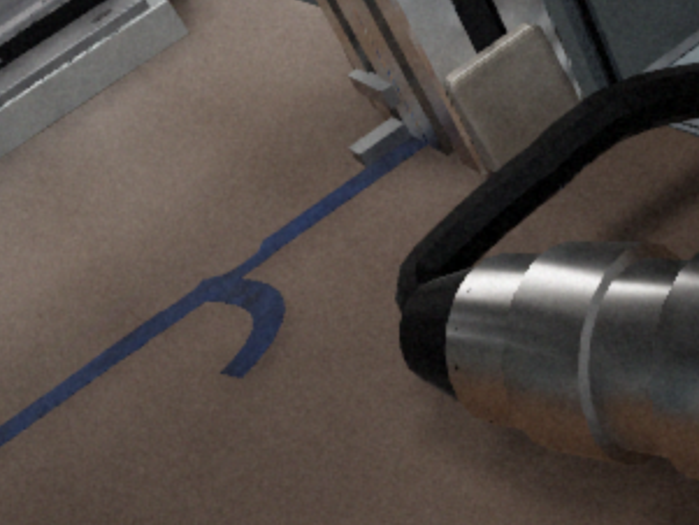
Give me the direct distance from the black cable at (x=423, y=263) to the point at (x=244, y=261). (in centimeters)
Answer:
~9.9 cm
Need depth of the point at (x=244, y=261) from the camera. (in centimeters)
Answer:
~25.1 cm
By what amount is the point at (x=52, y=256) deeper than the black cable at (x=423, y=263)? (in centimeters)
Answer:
~16.6 cm
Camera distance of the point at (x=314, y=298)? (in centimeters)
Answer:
~21.9 cm
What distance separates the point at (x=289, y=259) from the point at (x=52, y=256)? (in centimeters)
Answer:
~11.6 cm
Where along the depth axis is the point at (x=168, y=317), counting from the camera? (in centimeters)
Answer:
~24.7 cm
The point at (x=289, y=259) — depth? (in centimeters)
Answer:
~24.0 cm
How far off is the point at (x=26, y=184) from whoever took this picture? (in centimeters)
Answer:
~40.7 cm
